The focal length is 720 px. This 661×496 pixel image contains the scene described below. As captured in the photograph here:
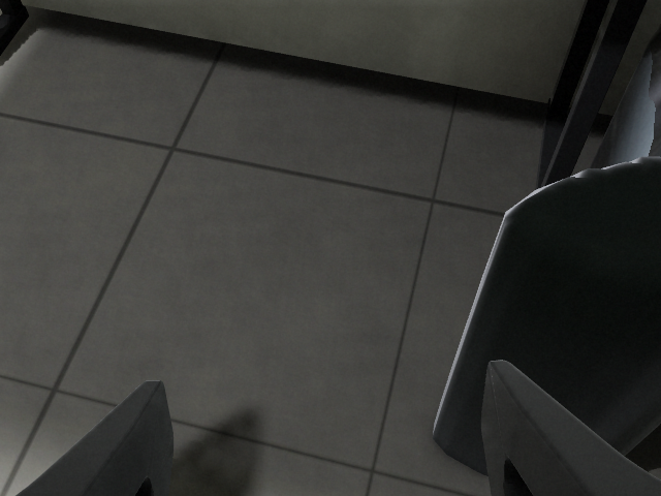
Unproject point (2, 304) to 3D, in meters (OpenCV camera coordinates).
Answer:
(-0.486, 0.083, 1.074)

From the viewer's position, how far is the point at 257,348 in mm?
1033

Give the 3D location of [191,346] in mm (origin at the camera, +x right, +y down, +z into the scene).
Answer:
(-199, 141, 1035)

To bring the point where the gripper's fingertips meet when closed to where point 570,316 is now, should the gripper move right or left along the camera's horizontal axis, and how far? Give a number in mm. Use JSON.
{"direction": "right", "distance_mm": 191}

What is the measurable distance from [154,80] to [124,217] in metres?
0.309

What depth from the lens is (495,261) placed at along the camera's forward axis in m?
0.588

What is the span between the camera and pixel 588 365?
0.618 metres

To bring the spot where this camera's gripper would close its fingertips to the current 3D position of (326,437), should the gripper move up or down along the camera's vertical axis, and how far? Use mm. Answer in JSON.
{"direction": "down", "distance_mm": 227}

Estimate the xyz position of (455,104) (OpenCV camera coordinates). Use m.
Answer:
(0.224, -0.255, 1.291)

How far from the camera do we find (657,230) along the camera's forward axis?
523 millimetres

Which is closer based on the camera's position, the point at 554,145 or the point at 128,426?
the point at 128,426

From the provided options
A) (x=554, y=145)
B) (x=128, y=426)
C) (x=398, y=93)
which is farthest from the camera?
(x=398, y=93)

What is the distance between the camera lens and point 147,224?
1151mm

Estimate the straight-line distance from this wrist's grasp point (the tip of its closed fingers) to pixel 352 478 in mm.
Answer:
861

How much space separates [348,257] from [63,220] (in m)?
0.460

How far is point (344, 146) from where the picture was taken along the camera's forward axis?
1239 millimetres

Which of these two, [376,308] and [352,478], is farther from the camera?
[376,308]

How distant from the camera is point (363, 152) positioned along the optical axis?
123.2 cm

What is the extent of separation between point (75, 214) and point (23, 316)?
0.621 feet

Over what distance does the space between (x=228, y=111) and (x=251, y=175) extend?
0.153m

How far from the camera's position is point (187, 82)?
1325mm

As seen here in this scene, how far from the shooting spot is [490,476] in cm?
11.2

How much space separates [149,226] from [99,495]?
1.099m

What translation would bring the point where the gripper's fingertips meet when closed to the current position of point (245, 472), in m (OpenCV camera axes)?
(-0.109, 0.266, 0.821)

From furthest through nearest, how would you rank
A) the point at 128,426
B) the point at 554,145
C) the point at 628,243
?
the point at 554,145
the point at 628,243
the point at 128,426

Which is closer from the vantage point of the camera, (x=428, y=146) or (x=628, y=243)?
(x=628, y=243)

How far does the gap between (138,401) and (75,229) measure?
1109 millimetres
